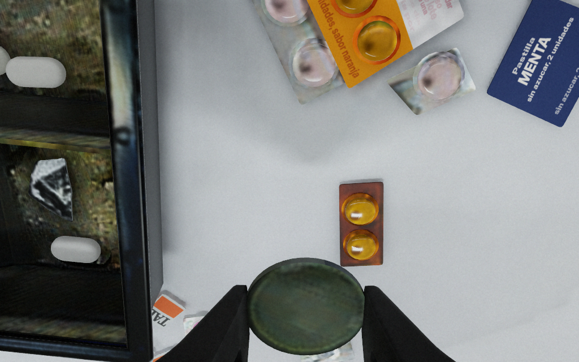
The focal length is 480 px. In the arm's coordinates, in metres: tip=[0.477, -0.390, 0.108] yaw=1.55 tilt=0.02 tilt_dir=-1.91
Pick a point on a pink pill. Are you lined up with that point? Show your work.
Pink pill: at (449, 69)
Where the gripper would land: (307, 205)
Offset right in the image ≈ 0.039 m
Offset up in the image ≈ 0.046 m
Image right, in the arm's axes = (cos(yaw), sin(yaw)) = (cos(1.55), sin(1.55)) = (0.021, 1.000)
Image up, in the arm's axes = (-sin(yaw), cos(yaw)) = (-1.000, 0.021)
Move = offset right × image right + offset up × image up = 0.039 × (0.021, 1.000) + 0.046 × (-1.000, 0.021) = (-0.045, 0.040) m
Target = tip + move = (0.477, -0.390) + (-0.045, 0.040) = (0.432, -0.350) m
Distance to move = √((-0.045)² + 0.040²) = 0.060 m
Lined up (within 0.02 m)? 0.060 ≥ 0.02, so no
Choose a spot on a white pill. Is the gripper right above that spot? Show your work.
White pill: at (86, 245)
Where the gripper would land: (307, 205)
Offset right in the image ≈ -0.074 m
Offset up in the image ≈ -0.013 m
Image right, in the arm's axes = (cos(yaw), sin(yaw)) = (cos(1.55), sin(1.55)) = (0.021, 1.000)
Image up, in the arm's axes = (-sin(yaw), cos(yaw)) = (-1.000, 0.021)
Move = offset right × image right + offset up × image up = -0.074 × (0.021, 1.000) + (-0.013) × (-1.000, 0.021) = (0.011, -0.074) m
Target = tip + move = (0.477, -0.390) + (0.011, -0.074) = (0.488, -0.464) m
Distance to move = √(0.011² + (-0.074)²) = 0.075 m
Lined up (within 0.02 m)? 0.075 ≥ 0.02, so no
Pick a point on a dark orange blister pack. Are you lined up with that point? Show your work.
Dark orange blister pack: at (363, 209)
Where the gripper would land: (307, 205)
Offset right in the image ≈ 0.018 m
Offset up in the image ≈ 0.001 m
Image right, in the arm's axes = (cos(yaw), sin(yaw)) = (cos(1.55), sin(1.55)) = (0.021, 1.000)
Image up, in the arm's axes = (-sin(yaw), cos(yaw)) = (-1.000, 0.021)
Move = offset right × image right + offset up × image up = 0.018 × (0.021, 1.000) + 0.001 × (-1.000, 0.021) = (-0.001, 0.018) m
Target = tip + move = (0.477, -0.390) + (-0.001, 0.018) = (0.476, -0.372) m
Distance to move = √((-0.001)² + 0.018²) = 0.018 m
Lined up (within 0.02 m)? 0.018 < 0.02, so yes
